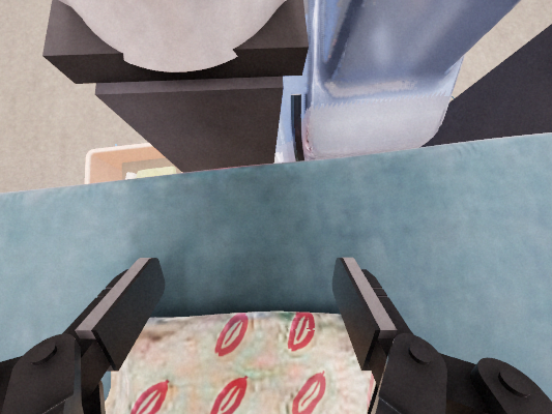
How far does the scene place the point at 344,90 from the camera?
0.321 m

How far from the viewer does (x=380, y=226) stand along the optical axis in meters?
0.136

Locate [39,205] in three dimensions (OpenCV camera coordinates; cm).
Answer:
(-15.4, -0.1, 12.4)

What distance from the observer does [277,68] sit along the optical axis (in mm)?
148

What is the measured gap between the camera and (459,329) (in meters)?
0.127

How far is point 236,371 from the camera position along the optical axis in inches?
3.79

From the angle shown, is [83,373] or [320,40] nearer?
[83,373]

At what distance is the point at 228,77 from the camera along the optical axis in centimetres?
15.1

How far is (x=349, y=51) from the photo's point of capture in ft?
0.850

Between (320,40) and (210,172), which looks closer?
(210,172)

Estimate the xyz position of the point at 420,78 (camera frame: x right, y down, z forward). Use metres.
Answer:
(0.222, -0.199, 0.325)

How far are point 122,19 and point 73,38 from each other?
5.2 centimetres

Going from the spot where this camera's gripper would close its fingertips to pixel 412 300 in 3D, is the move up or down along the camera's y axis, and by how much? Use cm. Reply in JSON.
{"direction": "down", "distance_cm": 2.8}

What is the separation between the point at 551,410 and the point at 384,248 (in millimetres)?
88

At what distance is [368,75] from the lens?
30.0cm

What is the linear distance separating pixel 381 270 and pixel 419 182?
6.6 cm

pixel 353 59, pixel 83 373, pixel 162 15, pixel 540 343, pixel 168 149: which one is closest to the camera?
pixel 83 373

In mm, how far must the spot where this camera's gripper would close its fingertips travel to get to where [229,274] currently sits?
28

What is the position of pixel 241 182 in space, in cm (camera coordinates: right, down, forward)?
(-2.4, -1.6, 13.6)

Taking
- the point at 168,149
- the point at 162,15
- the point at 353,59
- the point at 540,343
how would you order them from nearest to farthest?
the point at 162,15 → the point at 540,343 → the point at 168,149 → the point at 353,59

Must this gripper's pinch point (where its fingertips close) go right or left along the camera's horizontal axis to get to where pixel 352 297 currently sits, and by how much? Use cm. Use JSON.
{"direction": "right", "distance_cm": 4.4}

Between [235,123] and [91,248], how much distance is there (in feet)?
0.490

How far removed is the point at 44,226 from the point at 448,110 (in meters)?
0.609

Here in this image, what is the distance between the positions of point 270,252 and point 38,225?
0.149m

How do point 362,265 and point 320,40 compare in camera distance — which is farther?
point 320,40

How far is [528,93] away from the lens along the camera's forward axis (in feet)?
0.989

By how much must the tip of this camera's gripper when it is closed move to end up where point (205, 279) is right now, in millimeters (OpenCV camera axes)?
(-29, 16, 18)
